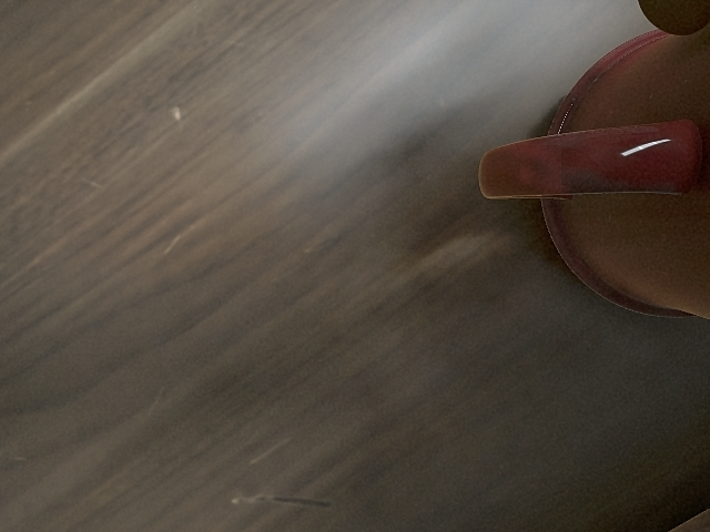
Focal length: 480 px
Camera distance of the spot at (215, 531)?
The depth is 186 mm.
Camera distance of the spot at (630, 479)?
The depth is 177 mm.
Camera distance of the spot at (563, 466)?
The depth is 177 mm.
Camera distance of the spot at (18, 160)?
The depth is 176 mm.
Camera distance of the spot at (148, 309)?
The depth is 179 mm.
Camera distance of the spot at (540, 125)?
The depth is 166 mm.
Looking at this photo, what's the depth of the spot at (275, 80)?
Depth: 169 mm.
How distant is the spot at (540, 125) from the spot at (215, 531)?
Best guess: 193 mm.
